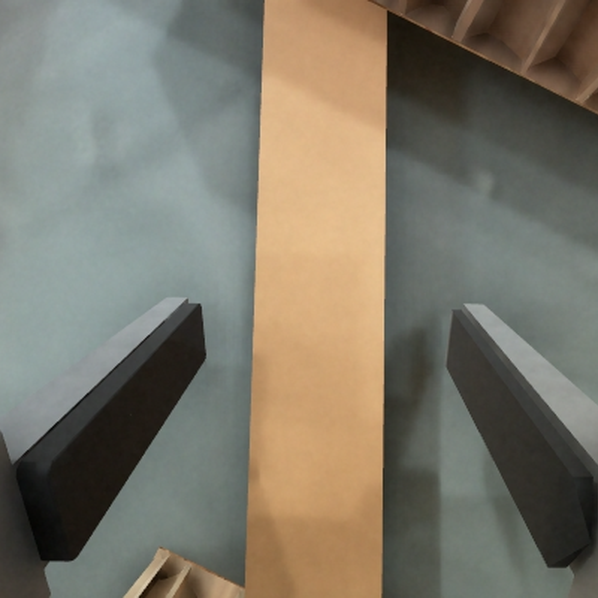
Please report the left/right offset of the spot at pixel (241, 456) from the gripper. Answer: Left by 0.9 inches.
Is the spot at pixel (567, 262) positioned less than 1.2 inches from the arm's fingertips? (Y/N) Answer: N.
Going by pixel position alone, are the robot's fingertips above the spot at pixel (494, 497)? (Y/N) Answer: Y.
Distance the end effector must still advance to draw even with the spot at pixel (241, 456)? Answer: 0.3 inches.
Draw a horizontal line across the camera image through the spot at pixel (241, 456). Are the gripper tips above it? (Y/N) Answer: Y.
